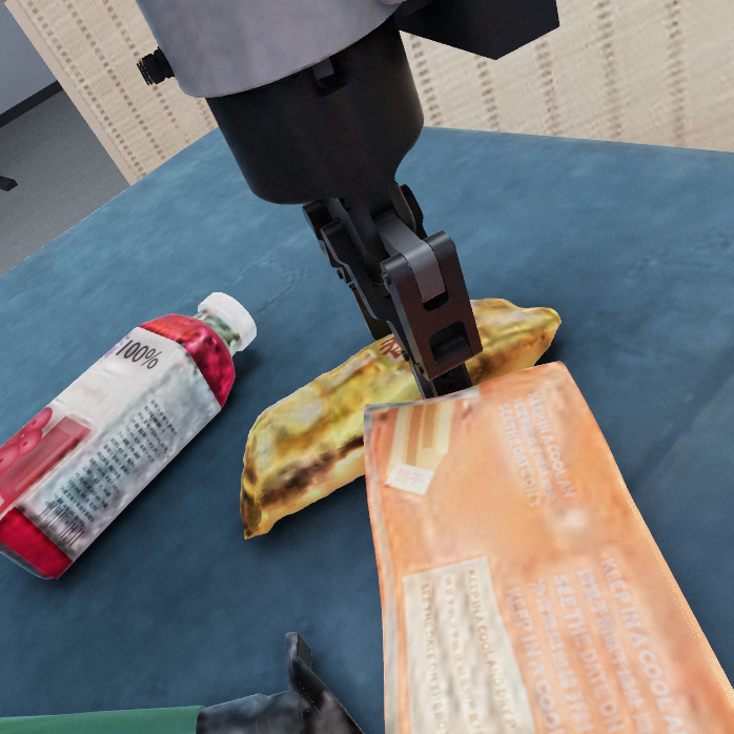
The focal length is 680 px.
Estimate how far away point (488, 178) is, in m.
0.50
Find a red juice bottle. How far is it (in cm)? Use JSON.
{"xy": [170, 364], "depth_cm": 36.9}
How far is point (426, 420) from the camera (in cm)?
27.0
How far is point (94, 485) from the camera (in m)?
0.35
